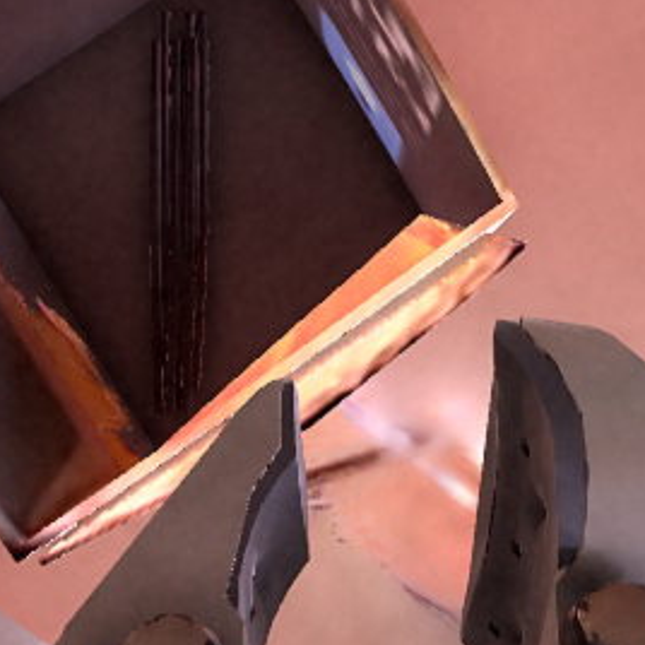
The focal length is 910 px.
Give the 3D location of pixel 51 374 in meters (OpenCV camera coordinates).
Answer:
(-0.075, 0.015, 0.255)

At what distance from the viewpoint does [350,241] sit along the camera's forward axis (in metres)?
0.30

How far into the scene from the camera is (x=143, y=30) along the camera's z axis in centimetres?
30.2

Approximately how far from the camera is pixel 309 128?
297 millimetres

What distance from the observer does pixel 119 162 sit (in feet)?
0.99

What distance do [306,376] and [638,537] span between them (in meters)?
0.12

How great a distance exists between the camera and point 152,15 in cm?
30.2

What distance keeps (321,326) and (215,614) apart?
10.7 centimetres

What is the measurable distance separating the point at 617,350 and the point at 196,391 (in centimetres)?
22.2

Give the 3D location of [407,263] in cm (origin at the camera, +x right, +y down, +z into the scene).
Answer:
(1.8, -1.2, 19.4)

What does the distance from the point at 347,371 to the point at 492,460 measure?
81mm

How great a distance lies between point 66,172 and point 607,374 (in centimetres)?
24.9

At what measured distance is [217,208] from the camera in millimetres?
299

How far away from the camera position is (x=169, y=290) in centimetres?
29.5

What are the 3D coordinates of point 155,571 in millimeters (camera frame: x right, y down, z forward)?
(-18, 27, 96)

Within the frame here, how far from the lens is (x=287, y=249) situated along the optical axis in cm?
29.8

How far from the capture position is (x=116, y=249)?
302 mm
